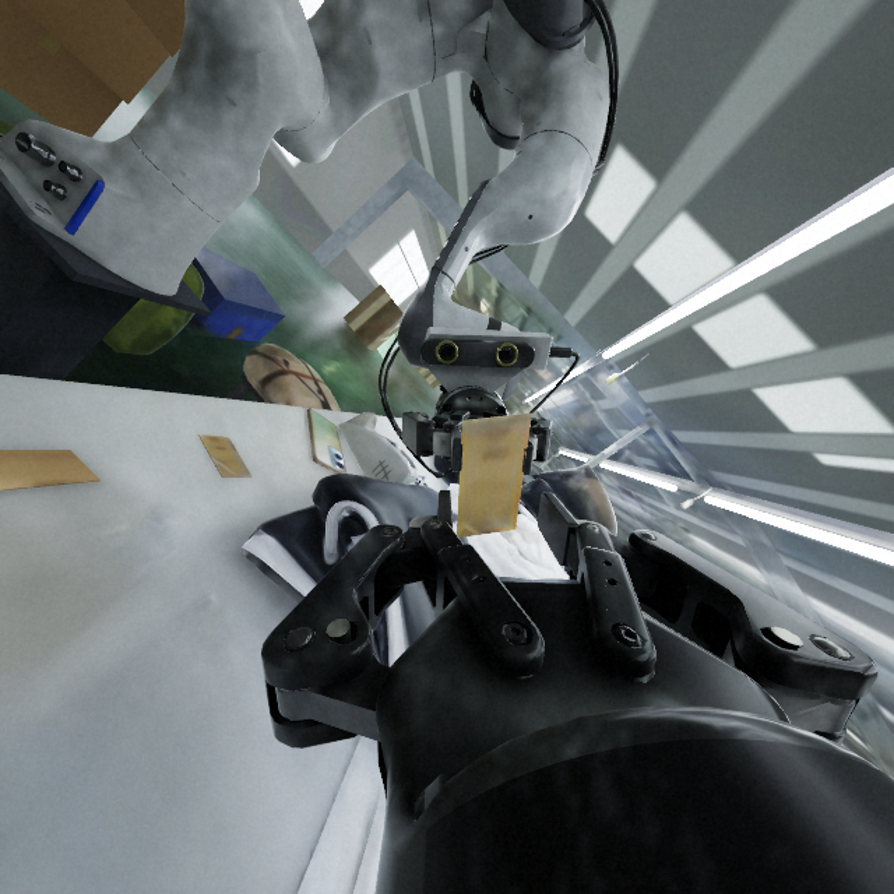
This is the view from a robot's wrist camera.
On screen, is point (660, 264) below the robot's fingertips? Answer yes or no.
No
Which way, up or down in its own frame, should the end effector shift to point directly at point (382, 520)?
Down
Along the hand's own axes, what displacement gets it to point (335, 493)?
Left: 16.5 cm, down: 7.4 cm, forward: 18.4 cm
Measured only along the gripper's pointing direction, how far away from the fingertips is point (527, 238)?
32.1 cm
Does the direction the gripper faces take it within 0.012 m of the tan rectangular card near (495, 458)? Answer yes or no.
No
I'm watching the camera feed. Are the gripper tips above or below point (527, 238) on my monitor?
Below
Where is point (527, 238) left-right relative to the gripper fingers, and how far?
Right: 8.8 cm
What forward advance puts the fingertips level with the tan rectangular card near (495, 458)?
1.5 cm
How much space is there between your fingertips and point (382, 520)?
23.4 cm
